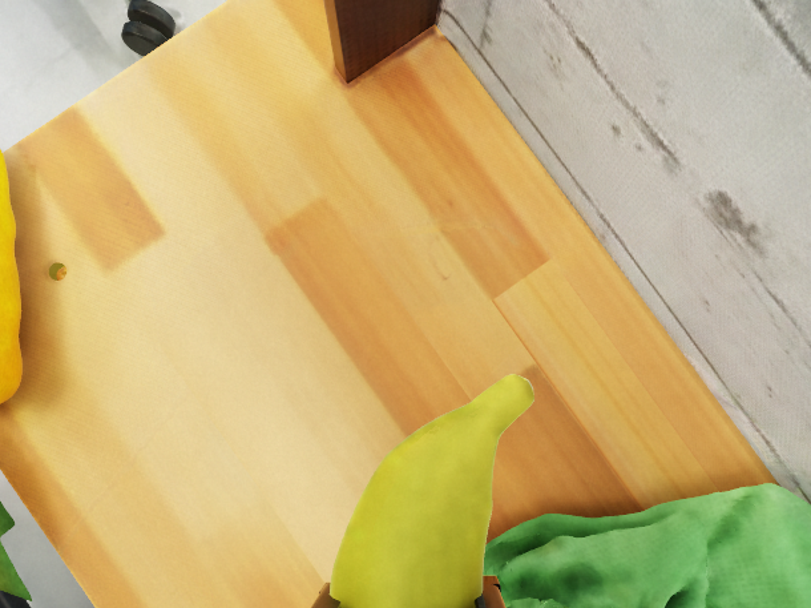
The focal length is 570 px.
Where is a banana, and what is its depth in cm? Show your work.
Location: (418, 560)
Edges: (337, 553), (482, 576)
Apparent size = sqrt((482 - 337)^2 + (576 - 553)^2) = 147 px
True size ≈ 3.1 cm
Depth = focal length * true size / apparent size = 570 * 3.1 / 147 = 12.0 cm
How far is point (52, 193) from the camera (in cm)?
22.9
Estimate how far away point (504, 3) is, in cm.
19.0
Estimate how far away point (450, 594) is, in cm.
11.2
